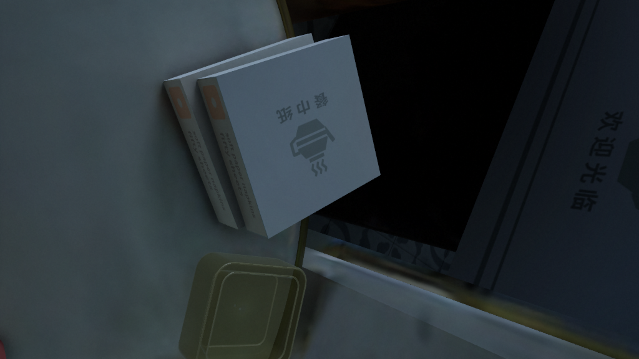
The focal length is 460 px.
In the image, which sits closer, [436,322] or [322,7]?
[436,322]

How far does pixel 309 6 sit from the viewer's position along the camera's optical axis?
541 millimetres

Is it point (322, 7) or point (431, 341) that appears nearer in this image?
point (431, 341)

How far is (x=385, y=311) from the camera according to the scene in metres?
0.387

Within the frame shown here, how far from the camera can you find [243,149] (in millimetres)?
311

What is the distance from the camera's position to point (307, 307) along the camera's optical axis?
0.451 metres

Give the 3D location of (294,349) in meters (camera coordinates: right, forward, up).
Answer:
(-0.023, 0.436, -0.160)

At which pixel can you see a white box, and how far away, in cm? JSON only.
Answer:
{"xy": [294, 167], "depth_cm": 33.8}

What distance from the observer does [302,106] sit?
337 mm

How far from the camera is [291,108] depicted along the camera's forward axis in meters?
0.331

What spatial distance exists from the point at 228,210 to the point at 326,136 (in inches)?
3.70

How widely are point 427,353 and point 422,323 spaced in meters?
0.023

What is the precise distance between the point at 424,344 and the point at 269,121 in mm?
202

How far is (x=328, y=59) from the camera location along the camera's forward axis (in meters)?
0.347

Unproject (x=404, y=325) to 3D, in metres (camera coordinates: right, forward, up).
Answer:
(0.067, 0.369, -0.116)

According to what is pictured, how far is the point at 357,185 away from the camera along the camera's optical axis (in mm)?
379

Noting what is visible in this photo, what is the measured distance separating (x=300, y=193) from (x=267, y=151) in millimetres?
43

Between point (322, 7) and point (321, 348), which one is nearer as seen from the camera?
point (321, 348)
